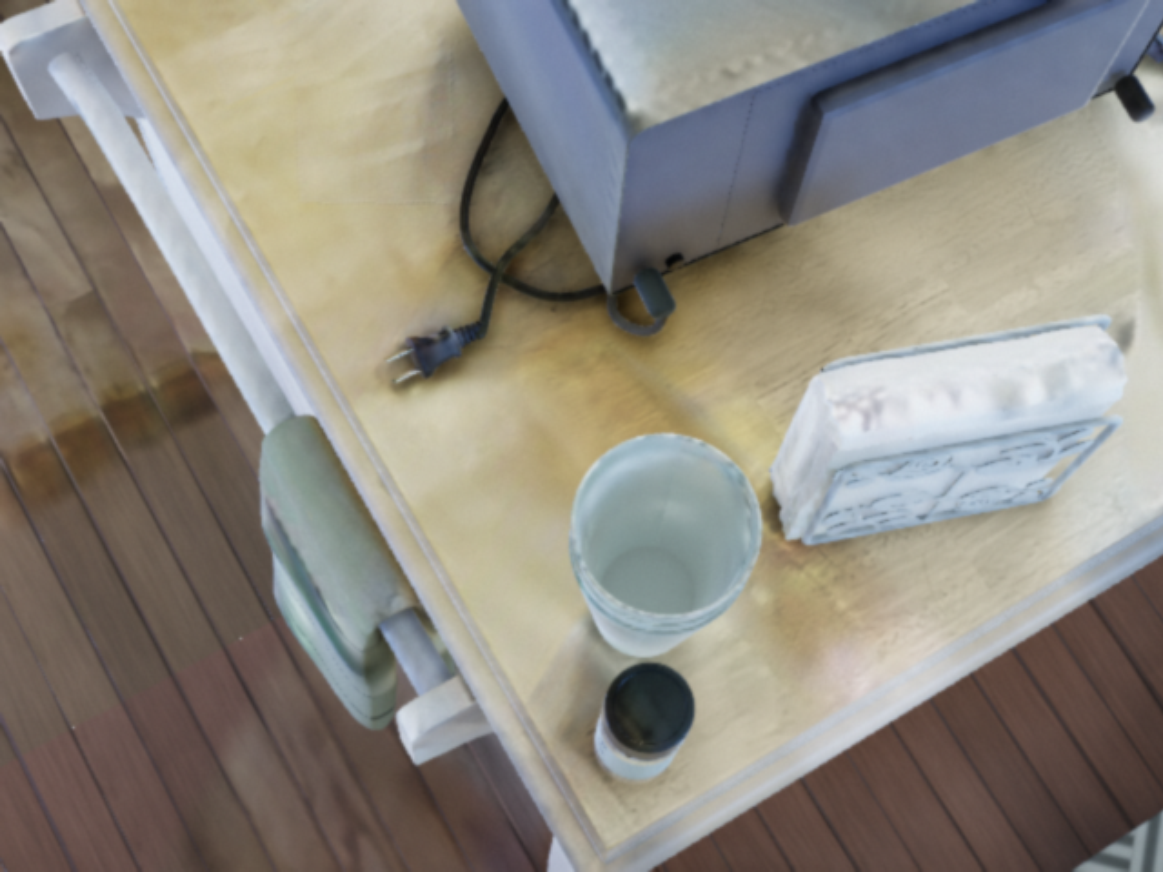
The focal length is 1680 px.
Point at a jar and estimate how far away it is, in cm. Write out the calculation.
Pixel: (642, 734)
Edges: (602, 703), (682, 742)
Apparent size = √((682 − 602)² + (742 − 703)²) = 89 px
Actual size ≈ 4.3 cm
Depth = focal length × actual size ÷ apparent size = 1680 × 4.3 ÷ 89 = 81.2 cm
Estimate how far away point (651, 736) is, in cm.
80.4
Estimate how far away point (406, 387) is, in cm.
96.1
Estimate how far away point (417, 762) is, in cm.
102.2
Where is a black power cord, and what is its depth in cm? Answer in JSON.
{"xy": [440, 351], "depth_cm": 95.2}
